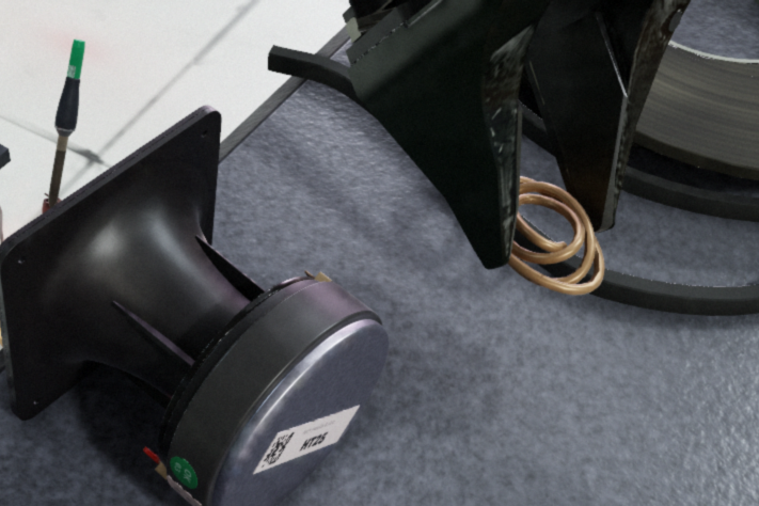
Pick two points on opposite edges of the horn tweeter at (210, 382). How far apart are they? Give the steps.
Real size ≈ 11.7 cm
Edges: (65, 197), (294, 489)
Size in the image = sqrt((294 - 65)^2 + (489 - 197)^2) = 371 px
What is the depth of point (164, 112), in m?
1.811
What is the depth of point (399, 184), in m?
0.515
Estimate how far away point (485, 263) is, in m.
0.434
